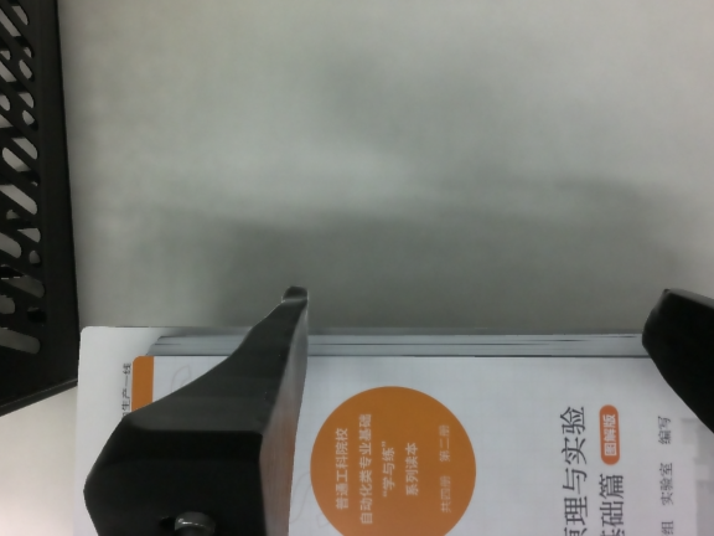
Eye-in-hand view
### Compute the depth of the spot at x=405, y=415 in camera coordinates. Report lengths in centimetres.
~12.7 cm

### Is the spot at x=236, y=209 more than 30 cm from where the picture was taken? Yes or no?
no

### If I'm looking through this camera, how far away is the spot at x=102, y=254 in centimetres?
~19.4 cm

